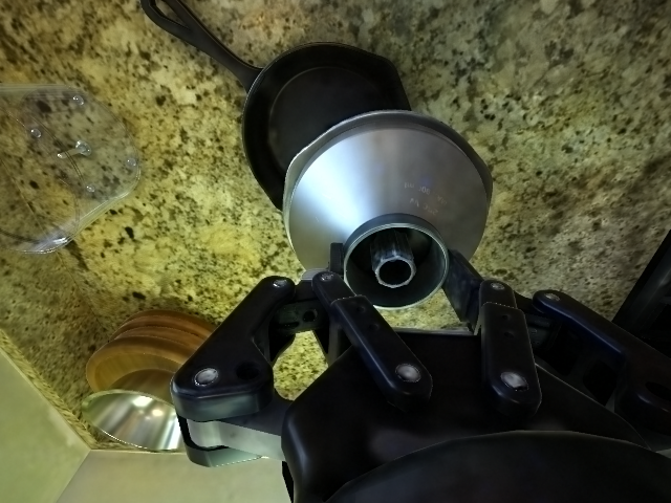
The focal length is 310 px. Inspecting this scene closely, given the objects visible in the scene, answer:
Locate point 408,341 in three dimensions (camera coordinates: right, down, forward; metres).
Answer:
(0.022, 0.027, 0.094)

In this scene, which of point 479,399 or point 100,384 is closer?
point 479,399

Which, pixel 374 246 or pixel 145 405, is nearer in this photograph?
pixel 374 246

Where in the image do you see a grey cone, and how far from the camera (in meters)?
[393,182], 0.158 meters

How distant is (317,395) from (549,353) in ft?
0.331

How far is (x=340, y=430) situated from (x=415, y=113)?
163 mm

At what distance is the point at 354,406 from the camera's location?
72 mm

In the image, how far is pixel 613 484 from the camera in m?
0.034

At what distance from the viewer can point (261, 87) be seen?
0.263 meters

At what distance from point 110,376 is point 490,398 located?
0.505m

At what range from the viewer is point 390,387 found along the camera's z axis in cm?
7.0

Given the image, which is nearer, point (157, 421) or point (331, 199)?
point (331, 199)

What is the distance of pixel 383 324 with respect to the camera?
89 mm

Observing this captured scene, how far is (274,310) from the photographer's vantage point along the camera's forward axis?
0.105 meters

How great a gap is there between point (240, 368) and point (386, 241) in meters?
0.109

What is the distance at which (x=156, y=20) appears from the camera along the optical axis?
0.777ft

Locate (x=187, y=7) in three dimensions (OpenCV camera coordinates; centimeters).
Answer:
(-11.3, -18.6, 23.3)

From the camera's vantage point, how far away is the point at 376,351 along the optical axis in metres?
0.079

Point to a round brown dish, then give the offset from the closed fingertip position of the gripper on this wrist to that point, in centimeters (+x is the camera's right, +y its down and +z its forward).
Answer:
(131,325), offset (-30.7, 9.6, 24.1)
